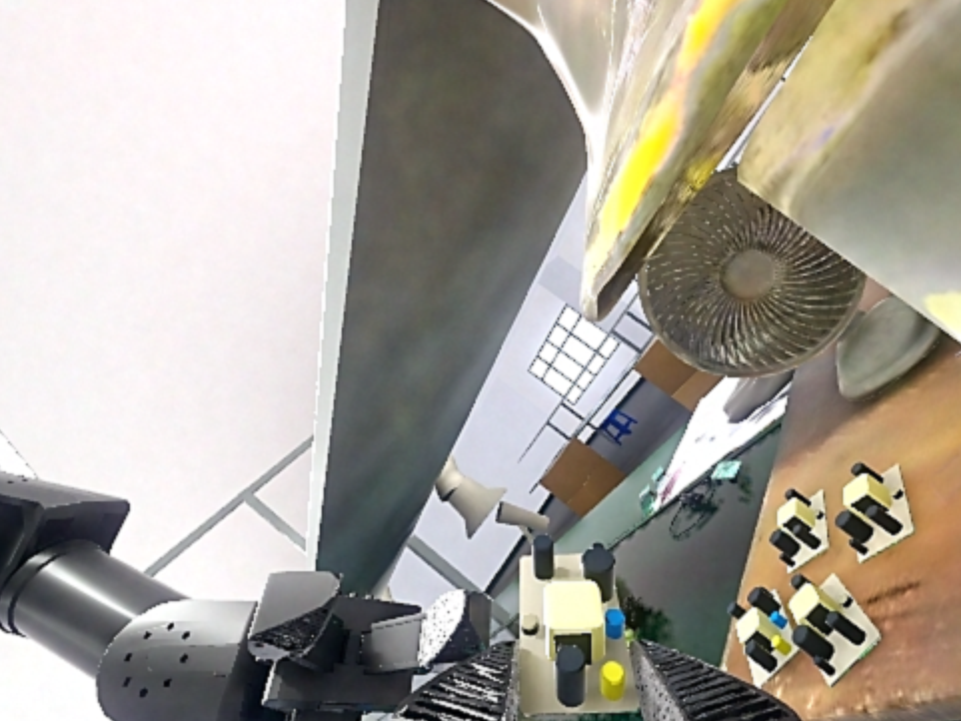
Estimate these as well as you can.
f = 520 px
How much is the width of the circuit board at pixel column 554, row 630? Give it in inches. 1.3
